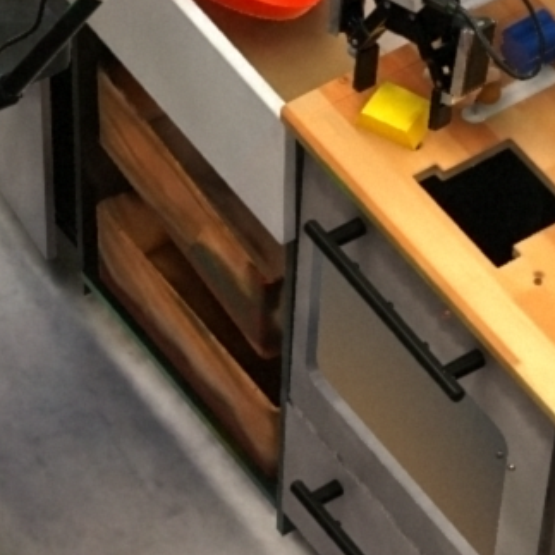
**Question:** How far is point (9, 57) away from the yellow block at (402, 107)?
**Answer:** It's about 1.1 ft.

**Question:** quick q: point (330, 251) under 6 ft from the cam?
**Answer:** No.

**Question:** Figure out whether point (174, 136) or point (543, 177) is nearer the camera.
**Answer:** Pretty sure it's point (543, 177).

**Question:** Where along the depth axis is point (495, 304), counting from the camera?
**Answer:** Estimated at 9.5 ft.

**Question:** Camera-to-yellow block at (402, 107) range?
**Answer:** It's 9.9 ft away.

